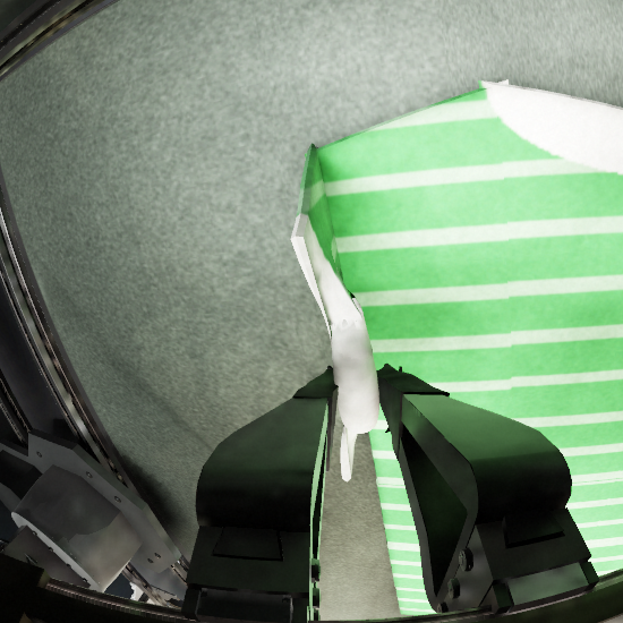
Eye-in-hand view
How far away does the spot at pixel (483, 429) sit from the point where this was shot?

Around 8.1 cm

If you measured from the camera, would the spot at pixel (393, 383) or the spot at pixel (436, 150) be closer?

The spot at pixel (393, 383)

Depth check: is the spot at pixel (340, 616) in front of the spot at pixel (369, 104) from the camera's point of view? Yes or no?

No

Does the camera see the spot at pixel (68, 523) from a shorter distance than the spot at pixel (373, 315)? Yes or no?

No

The spot at pixel (373, 315) from the spot at pixel (68, 523), distance?

Around 34.3 cm

